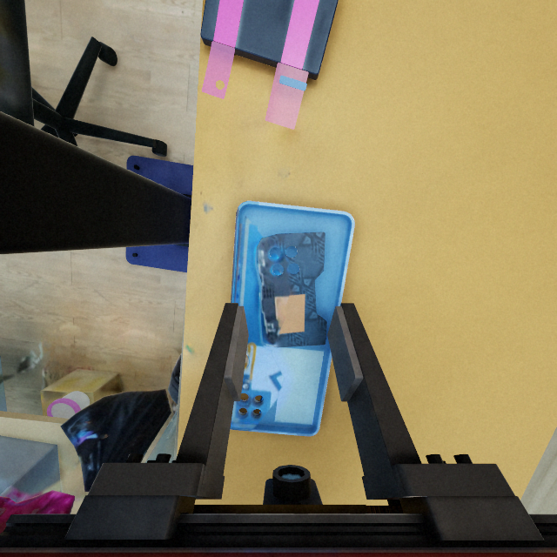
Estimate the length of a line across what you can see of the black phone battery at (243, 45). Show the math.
True span ≈ 6.5 cm
Opposite edges: (200, 34), (321, 66)
Span in the image = √((321 - 200)² + (66 - 34)²) = 125 px
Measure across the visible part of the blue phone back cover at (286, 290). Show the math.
True span ≈ 16.6 cm
Opposite edges: (271, 433), (296, 206)
Span in the image = √((296 - 271)² + (433 - 206)²) = 228 px
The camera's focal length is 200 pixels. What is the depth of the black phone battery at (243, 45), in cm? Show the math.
Distance from the camera = focal length × true span / span in the image = 200 × 6.5 / 125 = 10.4 cm
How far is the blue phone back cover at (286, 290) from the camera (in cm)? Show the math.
Distance from the camera = focal length × true span / span in the image = 200 × 16.6 / 228 = 14.6 cm
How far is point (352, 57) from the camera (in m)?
0.113
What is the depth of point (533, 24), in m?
0.110
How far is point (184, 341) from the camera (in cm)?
14.7
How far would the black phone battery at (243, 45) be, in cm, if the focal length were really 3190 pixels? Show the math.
Distance from the camera = focal length × true span / span in the image = 3190 × 6.5 / 125 = 165.9 cm
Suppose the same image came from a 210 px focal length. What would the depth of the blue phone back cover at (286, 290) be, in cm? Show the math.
Distance from the camera = focal length × true span / span in the image = 210 × 16.6 / 228 = 15.3 cm
